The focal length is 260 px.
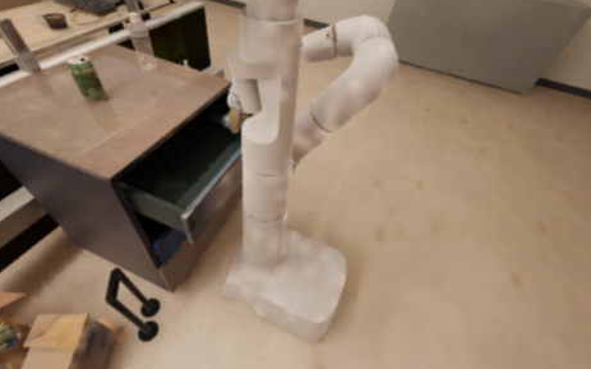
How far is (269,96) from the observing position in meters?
0.546

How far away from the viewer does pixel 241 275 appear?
3.640ft

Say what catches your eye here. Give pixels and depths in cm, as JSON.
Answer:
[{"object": "green soda can", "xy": [77, 70], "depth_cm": 73.7}, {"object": "clear plastic water bottle", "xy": [138, 31], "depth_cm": 87.3}]

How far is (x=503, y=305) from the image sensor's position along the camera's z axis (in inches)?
55.30

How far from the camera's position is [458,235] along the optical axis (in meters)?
1.672

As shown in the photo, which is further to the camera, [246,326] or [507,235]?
[507,235]

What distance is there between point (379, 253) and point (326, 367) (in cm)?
65.2

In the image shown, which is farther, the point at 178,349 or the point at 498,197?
the point at 498,197

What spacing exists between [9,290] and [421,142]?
2.796m

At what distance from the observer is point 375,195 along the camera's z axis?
5.924 ft

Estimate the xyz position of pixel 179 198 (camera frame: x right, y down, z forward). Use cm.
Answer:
(-38.4, 4.6, 83.9)

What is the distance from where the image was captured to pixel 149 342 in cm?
108.4

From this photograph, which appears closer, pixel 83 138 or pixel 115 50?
pixel 83 138

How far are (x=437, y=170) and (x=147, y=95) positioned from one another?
202.5cm

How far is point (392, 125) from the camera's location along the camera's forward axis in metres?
2.415

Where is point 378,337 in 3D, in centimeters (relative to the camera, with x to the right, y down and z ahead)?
(38.1, 70.7, 122.0)

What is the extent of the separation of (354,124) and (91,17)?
1994 millimetres

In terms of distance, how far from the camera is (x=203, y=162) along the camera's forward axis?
959 millimetres
